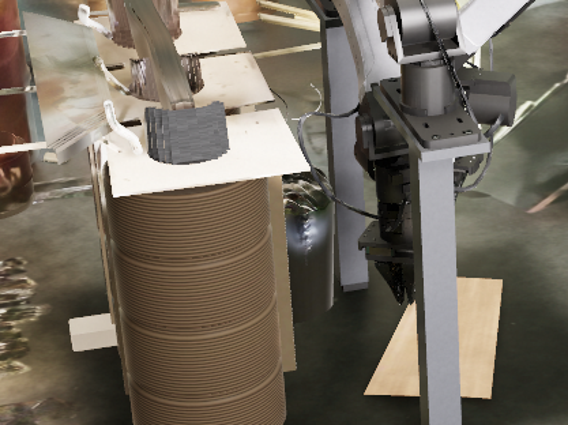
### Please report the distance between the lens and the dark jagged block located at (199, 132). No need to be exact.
About 203 centimeters.

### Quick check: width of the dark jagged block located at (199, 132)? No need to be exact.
About 9 centimeters.

